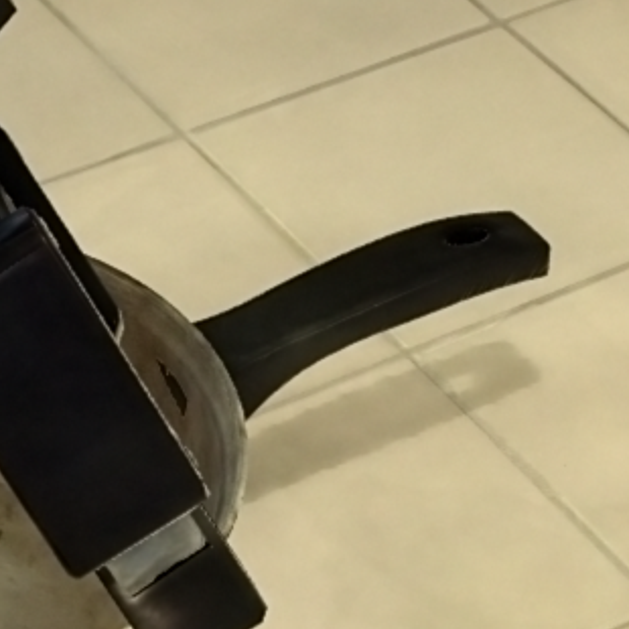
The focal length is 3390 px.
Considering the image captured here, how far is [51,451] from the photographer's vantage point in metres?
0.542

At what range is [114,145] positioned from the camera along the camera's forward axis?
0.953 m

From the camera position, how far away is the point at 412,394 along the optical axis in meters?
0.875

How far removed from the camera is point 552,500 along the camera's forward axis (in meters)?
0.847

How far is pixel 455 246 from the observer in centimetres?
83.9

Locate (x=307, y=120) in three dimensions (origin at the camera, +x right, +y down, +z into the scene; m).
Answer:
(-0.002, -0.055, 0.966)

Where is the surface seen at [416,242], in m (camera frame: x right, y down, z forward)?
(0.025, -0.018, 0.839)

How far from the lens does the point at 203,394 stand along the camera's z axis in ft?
2.598

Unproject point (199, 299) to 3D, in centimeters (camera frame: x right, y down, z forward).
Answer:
(-3.0, -0.4, 90.2)

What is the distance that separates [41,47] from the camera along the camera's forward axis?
0.988 metres

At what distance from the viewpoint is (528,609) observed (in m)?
0.816

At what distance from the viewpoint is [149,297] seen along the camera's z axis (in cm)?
81.1
